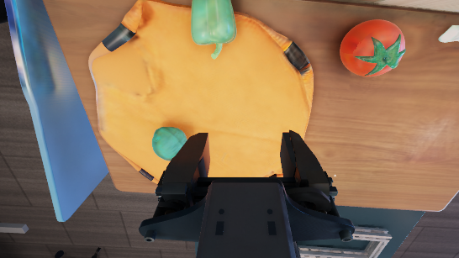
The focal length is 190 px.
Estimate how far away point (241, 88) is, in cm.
26.4
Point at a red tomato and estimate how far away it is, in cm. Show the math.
Position in the image: (369, 42)
Opposite edges: (360, 23), (385, 73)
Apparent span = sqrt((385 - 360)**2 + (73 - 23)**2) = 56 px
Real span ~ 6.0 cm
Distance from the camera = focal length * real span / apparent span = 190 * 6.0 / 56 = 20.4 cm
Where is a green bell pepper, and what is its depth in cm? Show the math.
Position in the image: (213, 18)
Opposite edges: (190, 24), (235, 19)
Apparent span = sqrt((235 - 190)**2 + (24 - 19)**2) = 45 px
Real span ~ 4.6 cm
Distance from the camera = focal length * real span / apparent span = 190 * 4.6 / 45 = 19.4 cm
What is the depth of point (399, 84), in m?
0.26
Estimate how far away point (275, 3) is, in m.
0.22
